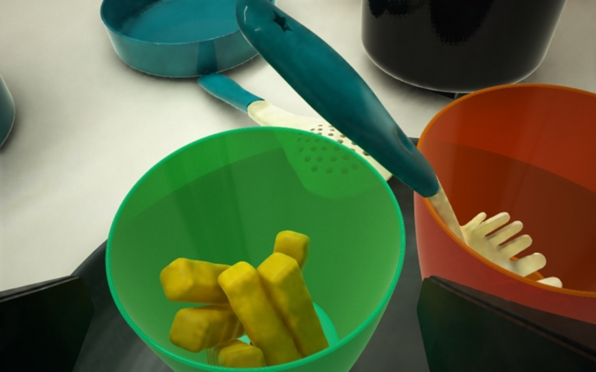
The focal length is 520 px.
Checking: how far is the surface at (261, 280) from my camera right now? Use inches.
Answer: 6.3 inches.
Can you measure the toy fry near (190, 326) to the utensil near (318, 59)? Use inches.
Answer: 3.4 inches.
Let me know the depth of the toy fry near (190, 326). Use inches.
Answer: 5.9 inches.
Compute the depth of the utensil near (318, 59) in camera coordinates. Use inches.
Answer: 4.2 inches.
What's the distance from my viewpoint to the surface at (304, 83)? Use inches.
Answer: 4.0 inches.
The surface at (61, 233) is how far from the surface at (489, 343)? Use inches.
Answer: 8.7 inches.
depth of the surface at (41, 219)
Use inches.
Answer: 9.9 inches.
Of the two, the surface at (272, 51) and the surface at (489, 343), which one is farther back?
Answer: The surface at (272, 51).
